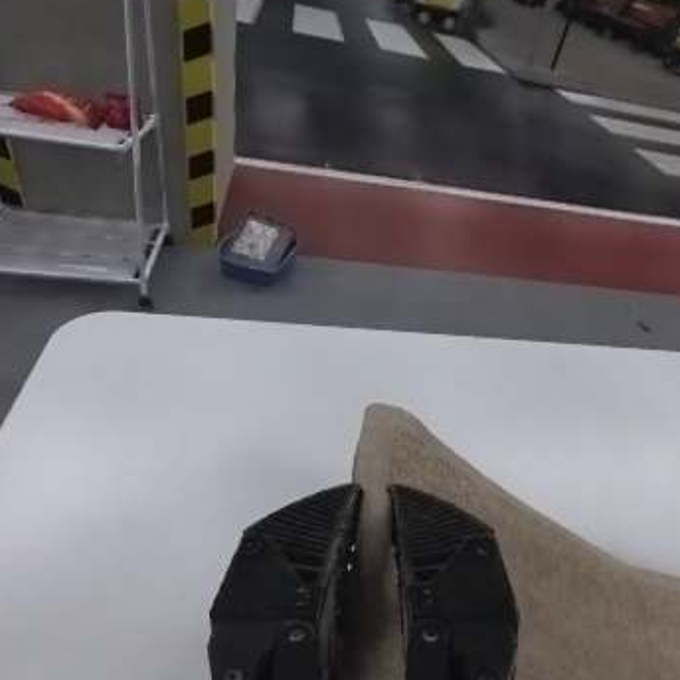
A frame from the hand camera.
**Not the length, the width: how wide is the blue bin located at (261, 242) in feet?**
Around 0.8 ft across.

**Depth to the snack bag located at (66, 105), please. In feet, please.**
The snack bag located at (66, 105) sits about 4.8 ft away.

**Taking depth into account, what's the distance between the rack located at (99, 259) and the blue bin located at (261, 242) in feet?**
It's about 1.7 ft.

